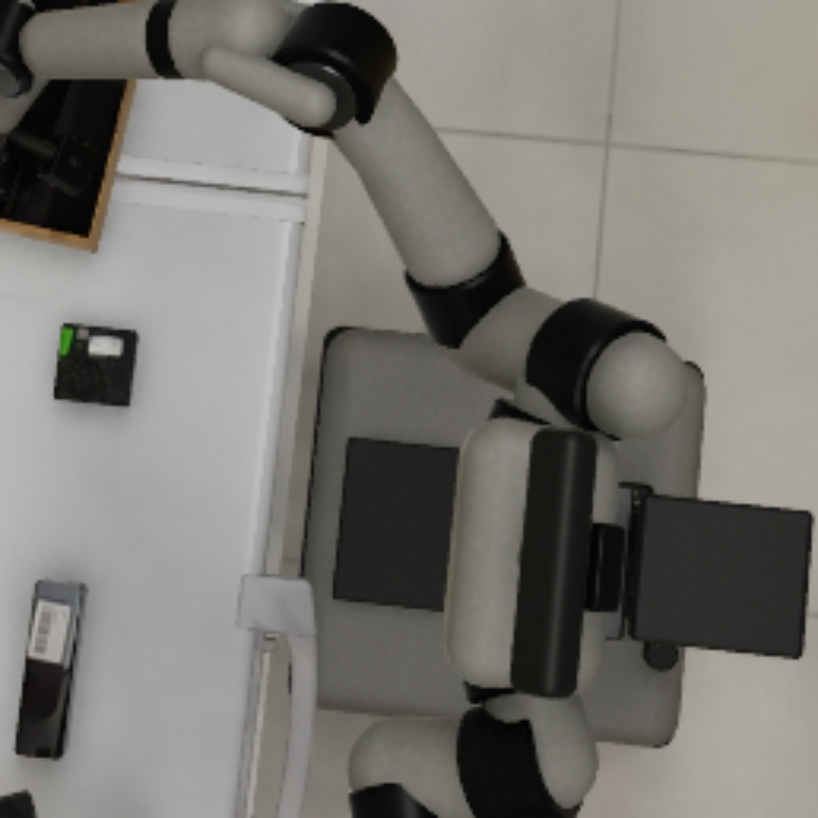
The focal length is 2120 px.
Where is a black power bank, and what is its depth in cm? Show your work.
Location: (36, 733)
Edges: (40, 757), (62, 580)
Span in the image = sqrt((62 - 40)^2 + (757 - 580)^2) = 178 px
Real span: about 15.6 cm
Distance from the camera = focal length * real span / span in the image = 2120 * 15.6 / 178 = 185.8 cm
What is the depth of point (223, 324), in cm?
196.7
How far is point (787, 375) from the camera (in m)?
2.798
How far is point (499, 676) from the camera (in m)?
1.552
